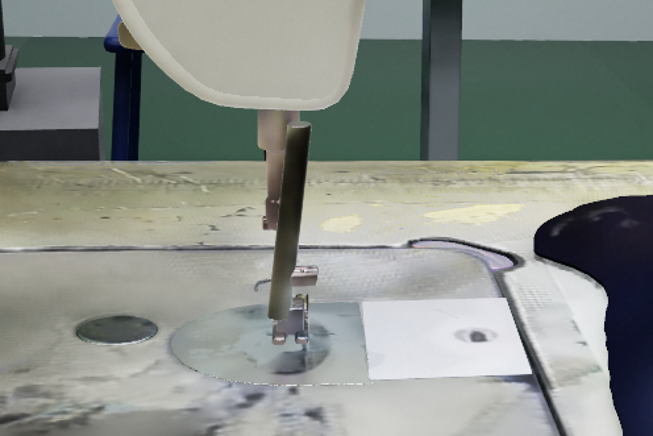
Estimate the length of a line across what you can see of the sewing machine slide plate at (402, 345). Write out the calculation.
Real size ≈ 4.5 cm
Edges: (366, 341), (518, 335)
Size in pixels = √((518 - 366)² + (341 - 335)²) = 152 px
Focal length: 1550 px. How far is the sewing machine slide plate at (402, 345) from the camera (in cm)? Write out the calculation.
Depth = focal length · real size / size in pixels = 1550 · 4.5 / 152 = 45.9 cm
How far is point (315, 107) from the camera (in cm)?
40.4
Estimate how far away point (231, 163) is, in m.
0.63
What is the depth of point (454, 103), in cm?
194.0
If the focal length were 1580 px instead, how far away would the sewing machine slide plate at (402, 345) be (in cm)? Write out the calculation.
Depth = focal length · real size / size in pixels = 1580 · 4.5 / 152 = 46.8 cm
